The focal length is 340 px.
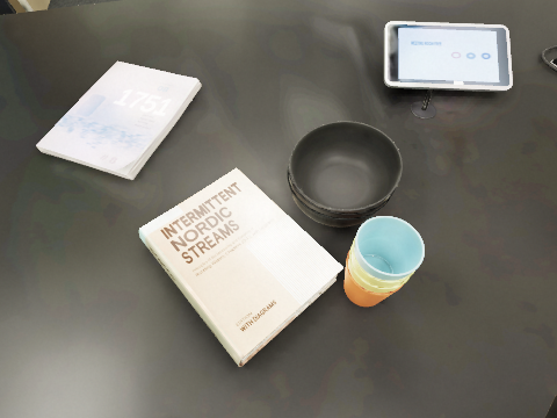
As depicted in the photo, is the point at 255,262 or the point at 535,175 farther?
the point at 535,175

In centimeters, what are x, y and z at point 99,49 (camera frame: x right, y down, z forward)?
(-44.4, -39.3, 85.0)

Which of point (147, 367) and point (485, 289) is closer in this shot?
point (147, 367)

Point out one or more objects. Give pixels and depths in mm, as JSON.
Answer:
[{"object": "black bowl", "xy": [341, 167], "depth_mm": 589}, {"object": "yellow cup", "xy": [355, 274], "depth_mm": 406}, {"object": "blue cup", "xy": [382, 239], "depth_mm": 437}, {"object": "white tablet", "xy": [416, 50], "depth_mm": 740}]

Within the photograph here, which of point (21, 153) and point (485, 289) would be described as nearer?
point (485, 289)

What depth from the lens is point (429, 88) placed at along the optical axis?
0.73 meters

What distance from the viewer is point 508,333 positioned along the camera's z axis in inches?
18.29

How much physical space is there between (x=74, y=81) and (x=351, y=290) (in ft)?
2.50

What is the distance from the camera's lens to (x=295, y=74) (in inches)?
31.22

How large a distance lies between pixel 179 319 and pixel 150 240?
123mm

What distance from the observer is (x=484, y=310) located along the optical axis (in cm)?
48.3

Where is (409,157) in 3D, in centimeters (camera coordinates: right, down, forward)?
(25.0, -9.8, 65.0)

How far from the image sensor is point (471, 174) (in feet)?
2.05

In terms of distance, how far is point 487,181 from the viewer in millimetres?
617

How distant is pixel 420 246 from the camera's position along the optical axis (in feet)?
1.27

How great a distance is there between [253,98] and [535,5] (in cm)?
87.2

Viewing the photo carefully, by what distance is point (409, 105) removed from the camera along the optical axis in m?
0.73

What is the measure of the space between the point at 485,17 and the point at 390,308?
2.919ft
